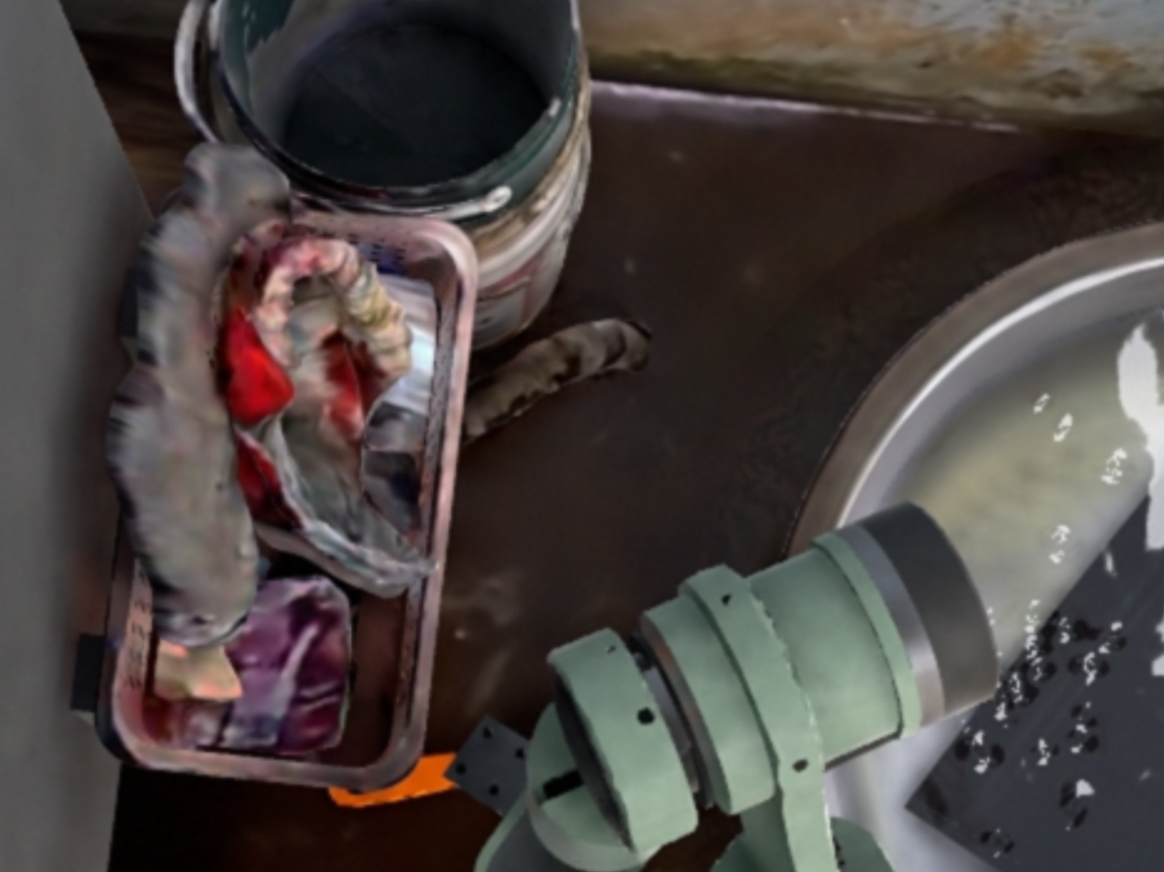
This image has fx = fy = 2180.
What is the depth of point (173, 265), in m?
0.908
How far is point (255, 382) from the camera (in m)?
0.894
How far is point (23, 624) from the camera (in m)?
0.868
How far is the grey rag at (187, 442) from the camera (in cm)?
93.4
